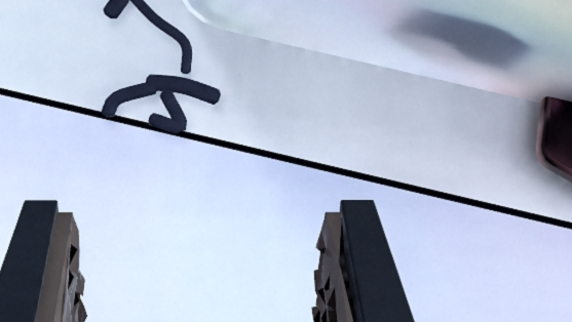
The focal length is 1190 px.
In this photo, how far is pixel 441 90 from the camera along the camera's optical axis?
282 millimetres

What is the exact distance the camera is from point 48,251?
13.7 centimetres

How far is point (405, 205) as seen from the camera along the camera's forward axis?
27.8 cm

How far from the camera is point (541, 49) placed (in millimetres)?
244

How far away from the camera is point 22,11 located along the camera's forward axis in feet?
0.921

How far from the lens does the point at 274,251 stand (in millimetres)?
274

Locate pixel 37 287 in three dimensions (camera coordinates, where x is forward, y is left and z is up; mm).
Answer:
(130, 27, -14)

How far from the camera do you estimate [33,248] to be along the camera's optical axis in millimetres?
136

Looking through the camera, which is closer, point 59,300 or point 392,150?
point 59,300

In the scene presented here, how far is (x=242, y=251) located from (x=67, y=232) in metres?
0.135

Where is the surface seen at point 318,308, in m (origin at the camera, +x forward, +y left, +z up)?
(0.147, -0.004, -0.018)

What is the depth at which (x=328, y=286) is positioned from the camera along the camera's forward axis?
0.139 m

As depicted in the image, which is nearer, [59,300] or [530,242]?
[59,300]

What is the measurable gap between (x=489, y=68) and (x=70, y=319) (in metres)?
0.150

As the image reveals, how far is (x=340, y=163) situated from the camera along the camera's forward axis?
278mm

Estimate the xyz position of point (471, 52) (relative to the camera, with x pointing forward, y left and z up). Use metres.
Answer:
(0.256, -0.039, 0.023)

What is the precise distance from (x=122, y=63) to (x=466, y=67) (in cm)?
7.9

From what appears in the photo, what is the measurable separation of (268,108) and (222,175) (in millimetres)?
19

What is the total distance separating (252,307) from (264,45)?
62 millimetres
